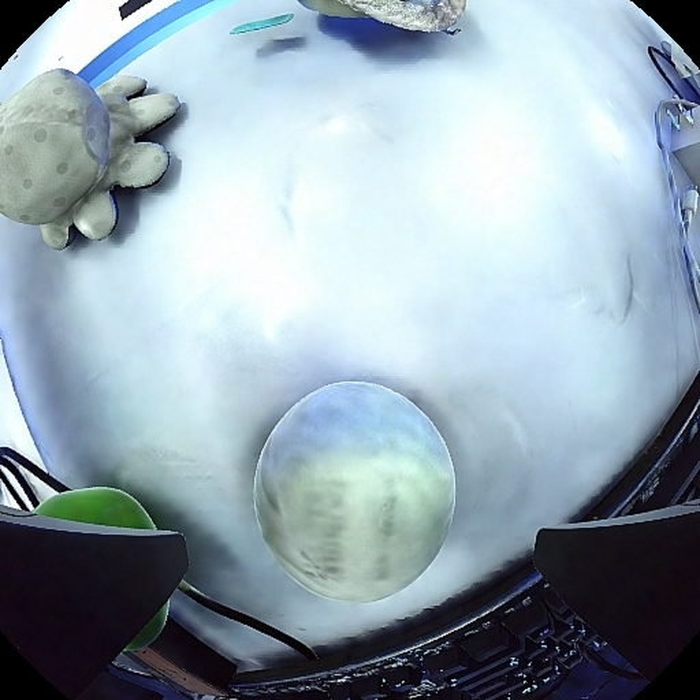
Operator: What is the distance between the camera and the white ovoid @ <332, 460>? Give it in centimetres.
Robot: Depth: 6.7 cm.
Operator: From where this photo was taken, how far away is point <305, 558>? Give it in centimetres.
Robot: Looks like 6.5 cm.
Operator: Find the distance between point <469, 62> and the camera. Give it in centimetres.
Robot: Close to 8.7 cm.
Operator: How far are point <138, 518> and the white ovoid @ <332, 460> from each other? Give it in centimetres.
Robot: Just about 10.5 cm.
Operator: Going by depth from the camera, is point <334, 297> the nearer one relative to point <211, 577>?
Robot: Yes
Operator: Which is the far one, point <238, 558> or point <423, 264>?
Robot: point <238, 558>
